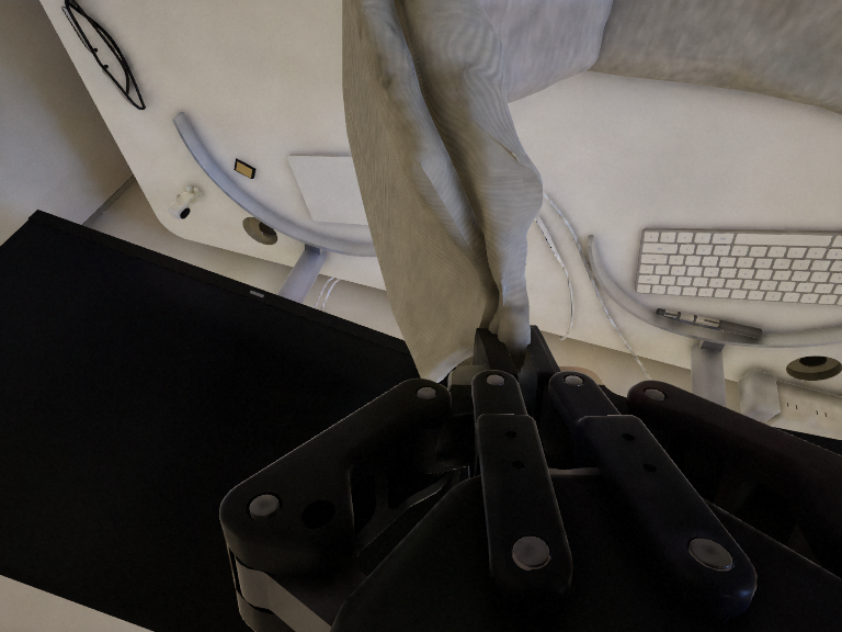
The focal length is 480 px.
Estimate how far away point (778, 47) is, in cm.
39.8
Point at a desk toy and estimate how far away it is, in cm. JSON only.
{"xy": [180, 205], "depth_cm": 77.5}
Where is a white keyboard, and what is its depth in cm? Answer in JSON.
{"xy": [679, 252], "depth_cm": 61.5}
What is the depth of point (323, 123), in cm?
63.0
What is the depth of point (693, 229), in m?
0.588
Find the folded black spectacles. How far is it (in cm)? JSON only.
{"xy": [110, 78], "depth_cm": 64.7}
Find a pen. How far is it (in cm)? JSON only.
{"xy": [719, 324], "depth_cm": 68.6}
